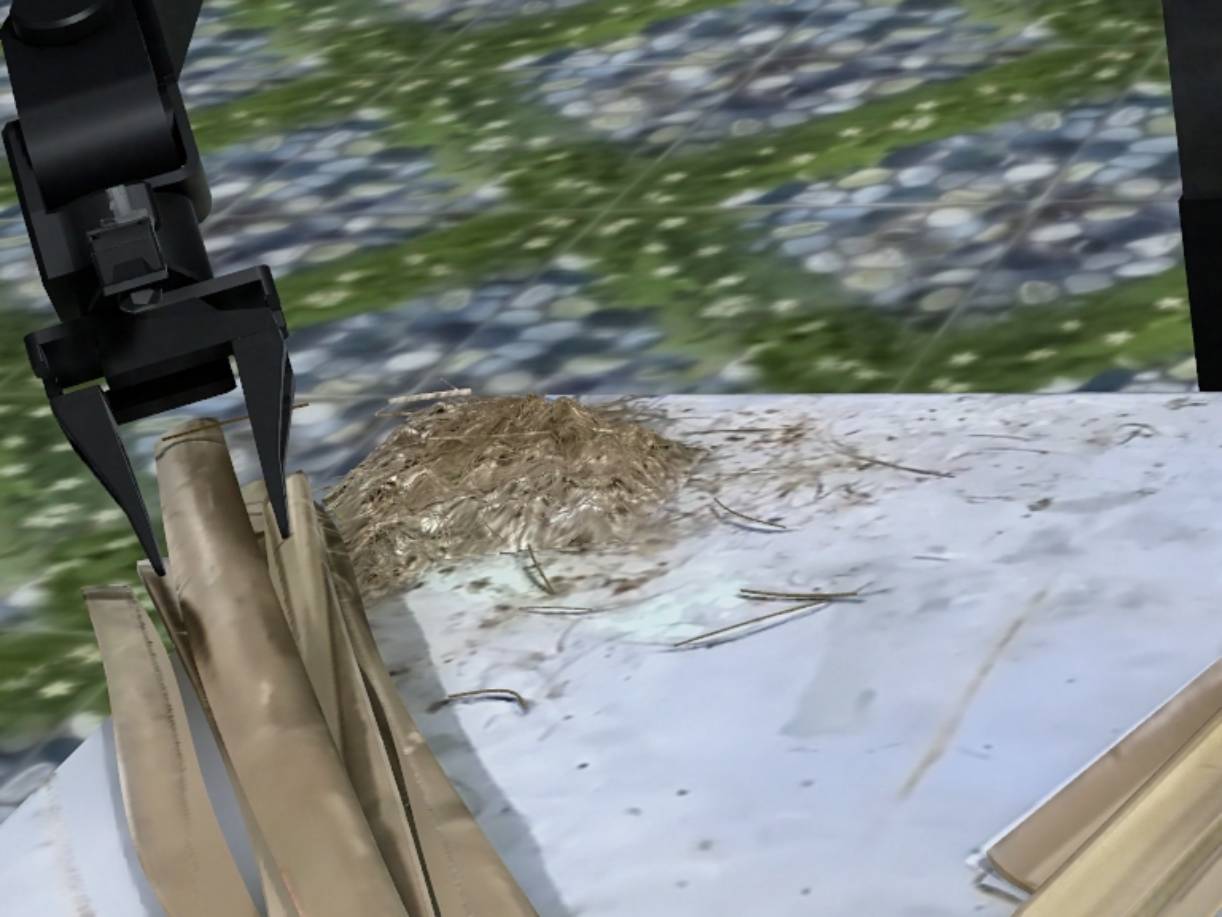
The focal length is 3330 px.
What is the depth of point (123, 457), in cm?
131.7
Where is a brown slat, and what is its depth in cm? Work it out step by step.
Location: (172, 850)
Opposite edges: (119, 769), (194, 743)
Size in the image = √((194 - 119)² + (769 - 743)²) = 79 px
True size ≈ 3.0 cm
Depth = focal length × true size / size in the image = 3330 × 3.0 / 79 = 126.5 cm
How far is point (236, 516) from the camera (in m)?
1.400
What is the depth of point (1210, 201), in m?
1.722
